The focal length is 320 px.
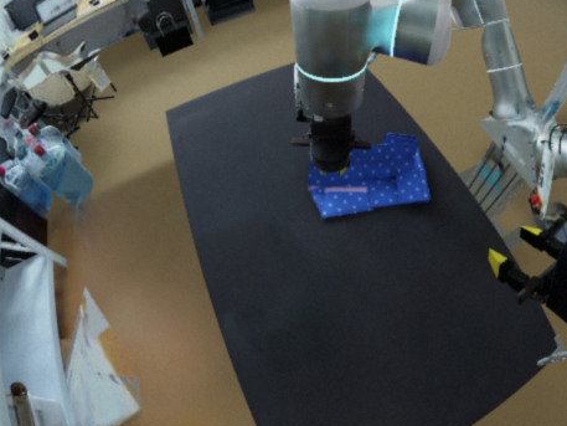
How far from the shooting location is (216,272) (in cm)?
71.5

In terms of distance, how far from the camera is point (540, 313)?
0.552 m

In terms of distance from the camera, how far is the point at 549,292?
0.288 m

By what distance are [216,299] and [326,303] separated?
24.2 cm

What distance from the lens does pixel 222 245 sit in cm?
74.4

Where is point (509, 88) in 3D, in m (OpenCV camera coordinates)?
(0.681, -0.361, 0.739)

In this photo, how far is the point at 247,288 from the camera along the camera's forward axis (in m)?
0.689

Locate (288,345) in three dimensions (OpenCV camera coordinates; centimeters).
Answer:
(1.0, 27.4, 62.2)

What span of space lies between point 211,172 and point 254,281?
12.95 inches

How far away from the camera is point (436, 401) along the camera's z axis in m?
0.521

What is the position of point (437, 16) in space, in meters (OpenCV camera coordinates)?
(0.217, -0.272, 0.352)

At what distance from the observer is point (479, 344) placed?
556 millimetres

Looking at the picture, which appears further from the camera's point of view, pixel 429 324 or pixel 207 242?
pixel 207 242

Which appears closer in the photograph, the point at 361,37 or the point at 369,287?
the point at 361,37

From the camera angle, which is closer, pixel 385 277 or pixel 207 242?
pixel 385 277

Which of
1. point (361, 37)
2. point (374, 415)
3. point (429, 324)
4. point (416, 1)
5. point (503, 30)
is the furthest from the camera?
point (503, 30)

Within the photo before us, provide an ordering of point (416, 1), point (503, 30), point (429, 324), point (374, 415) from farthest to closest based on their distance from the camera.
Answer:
point (503, 30), point (429, 324), point (374, 415), point (416, 1)

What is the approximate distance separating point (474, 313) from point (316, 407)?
387 mm

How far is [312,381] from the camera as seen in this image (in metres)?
0.582

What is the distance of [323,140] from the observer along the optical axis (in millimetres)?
509

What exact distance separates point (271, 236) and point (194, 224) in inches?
7.91

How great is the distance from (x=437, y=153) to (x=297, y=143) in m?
0.447

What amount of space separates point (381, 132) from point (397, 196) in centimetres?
20.9
